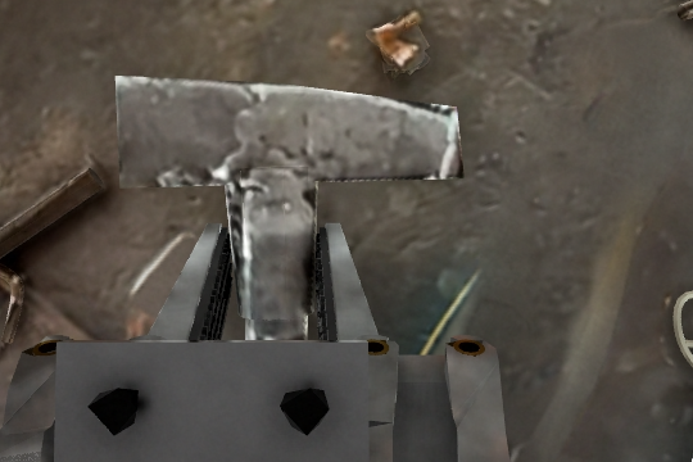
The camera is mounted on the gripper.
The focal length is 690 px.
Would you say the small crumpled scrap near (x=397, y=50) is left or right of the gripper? For the small crumpled scrap near (x=397, y=50), it's right.
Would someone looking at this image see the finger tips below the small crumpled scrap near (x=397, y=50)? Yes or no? Yes.
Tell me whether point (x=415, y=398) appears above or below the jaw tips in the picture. In the picture, point (x=415, y=398) is below the jaw tips.
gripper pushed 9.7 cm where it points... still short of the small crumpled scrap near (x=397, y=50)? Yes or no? No.
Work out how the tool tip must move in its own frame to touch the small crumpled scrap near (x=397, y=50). You'd move 4.2 cm to the right, 5.8 cm up and 4.7 cm forward.
